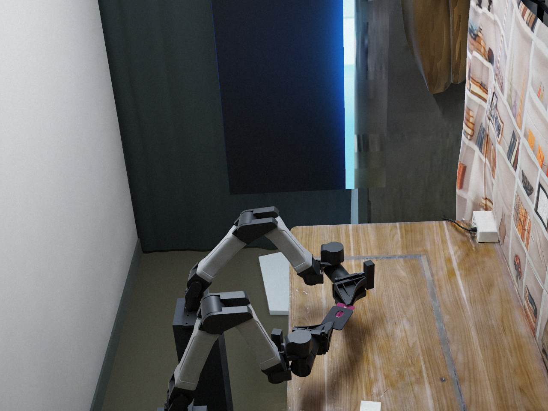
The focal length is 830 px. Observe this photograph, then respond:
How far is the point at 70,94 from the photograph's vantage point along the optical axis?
334.0 centimetres

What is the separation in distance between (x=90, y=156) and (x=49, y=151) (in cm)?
58.7

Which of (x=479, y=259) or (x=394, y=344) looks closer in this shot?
(x=394, y=344)

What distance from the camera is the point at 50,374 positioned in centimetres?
293.7

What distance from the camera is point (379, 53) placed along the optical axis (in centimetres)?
391.1

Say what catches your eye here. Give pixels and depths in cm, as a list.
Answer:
- white power outlet box (486,220): 295.7 cm
- card holder (345,317): 237.2 cm

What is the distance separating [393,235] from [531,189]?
0.650m

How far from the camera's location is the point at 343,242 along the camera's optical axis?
2977 mm

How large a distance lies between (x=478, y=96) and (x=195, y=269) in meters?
1.202

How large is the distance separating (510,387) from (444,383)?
179mm

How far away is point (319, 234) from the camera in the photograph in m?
3.035

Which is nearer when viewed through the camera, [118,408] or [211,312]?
[211,312]

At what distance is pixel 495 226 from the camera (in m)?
2.920

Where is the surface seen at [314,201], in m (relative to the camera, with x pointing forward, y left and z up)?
(4.373, -0.210, 0.021)

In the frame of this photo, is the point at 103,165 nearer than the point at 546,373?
No

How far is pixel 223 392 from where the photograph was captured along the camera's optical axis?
2791 mm

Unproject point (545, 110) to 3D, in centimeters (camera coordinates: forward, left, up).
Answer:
(229.8, -74.8, 26.2)

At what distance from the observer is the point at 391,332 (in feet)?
8.337
